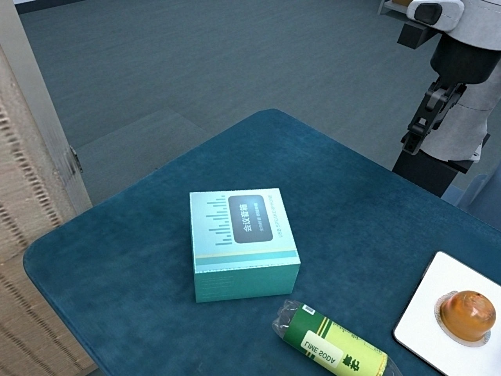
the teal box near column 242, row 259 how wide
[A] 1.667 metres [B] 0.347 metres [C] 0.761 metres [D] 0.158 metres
D
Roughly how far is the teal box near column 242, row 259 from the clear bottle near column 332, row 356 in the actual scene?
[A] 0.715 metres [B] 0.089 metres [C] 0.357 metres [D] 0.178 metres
D
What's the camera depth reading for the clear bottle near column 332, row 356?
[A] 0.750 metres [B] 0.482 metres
B
